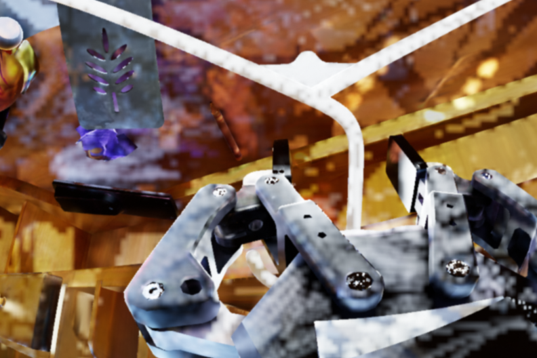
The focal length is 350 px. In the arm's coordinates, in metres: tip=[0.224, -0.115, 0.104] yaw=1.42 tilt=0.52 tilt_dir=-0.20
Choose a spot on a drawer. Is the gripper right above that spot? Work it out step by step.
Drawer: pixel (17, 300)
Where the gripper would land: (318, 19)
Offset right in the image ≈ -0.326 m
Offset up in the image ≈ -0.180 m
Image right, in the arm's axes = (cos(yaw), sin(yaw)) = (cos(1.42), sin(1.42)) = (0.150, 0.989)
Image up, in the arm's axes = (-sin(yaw), cos(yaw)) = (-0.989, 0.150)
Move = offset right × image right + offset up × image up = -0.326 × (0.150, 0.989) + (-0.180) × (-0.989, 0.150) = (0.129, -0.349) m
Goal = tip + move = (0.224, -0.115) + (0.129, -0.349) = (0.353, -0.464) m
Distance to move = √(0.129² + (-0.349)²) = 0.372 m
Lined up (within 0.02 m)? 0.372 ≥ 0.02, so no
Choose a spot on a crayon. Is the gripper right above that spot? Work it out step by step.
Crayon: pixel (230, 140)
Where the gripper would land: (318, 19)
Offset right in the image ≈ -0.080 m
Offset up in the image ≈ -0.137 m
Image right, in the arm's axes = (cos(yaw), sin(yaw)) = (cos(1.42), sin(1.42)) = (0.150, 0.989)
Image up, in the arm's axes = (-sin(yaw), cos(yaw)) = (-0.989, 0.150)
Move = offset right × image right + offset up × image up = -0.080 × (0.150, 0.989) + (-0.137) × (-0.989, 0.150) = (0.123, -0.100) m
Goal = tip + move = (0.224, -0.115) + (0.123, -0.100) = (0.347, -0.215) m
Distance to move = √(0.123² + (-0.100)²) = 0.159 m
Lined up (within 0.02 m)? 0.159 ≥ 0.02, so no
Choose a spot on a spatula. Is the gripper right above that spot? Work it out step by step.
Spatula: pixel (96, 108)
Where the gripper would land: (318, 19)
Offset right in the image ≈ -0.172 m
Offset up in the image ≈ -0.035 m
Image right, in the arm's axes = (cos(yaw), sin(yaw)) = (cos(1.42), sin(1.42)) = (0.150, 0.989)
Image up, in the arm's axes = (-sin(yaw), cos(yaw)) = (-0.989, 0.150)
Move = offset right × image right + offset up × image up = -0.172 × (0.150, 0.989) + (-0.035) × (-0.989, 0.150) = (0.009, -0.175) m
Goal = tip + move = (0.224, -0.115) + (0.009, -0.175) = (0.233, -0.290) m
Distance to move = √(0.009² + (-0.175)²) = 0.175 m
Lined up (within 0.02 m)? 0.175 ≥ 0.02, so no
